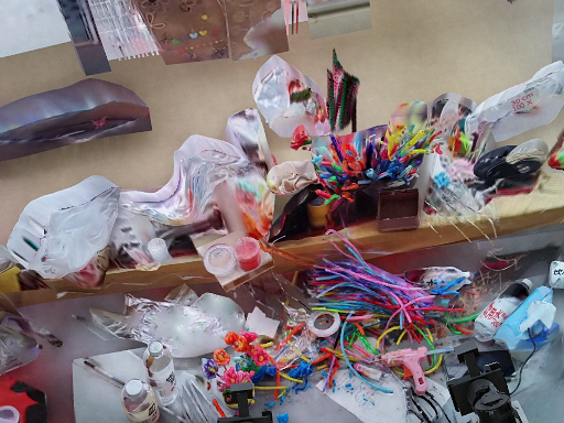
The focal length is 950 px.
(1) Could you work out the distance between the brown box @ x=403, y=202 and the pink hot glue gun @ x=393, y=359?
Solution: 0.38 metres
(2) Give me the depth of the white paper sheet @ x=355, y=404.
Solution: 2.17 metres
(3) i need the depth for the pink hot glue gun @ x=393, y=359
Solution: 2.19 metres
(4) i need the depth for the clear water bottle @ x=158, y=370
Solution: 2.05 metres
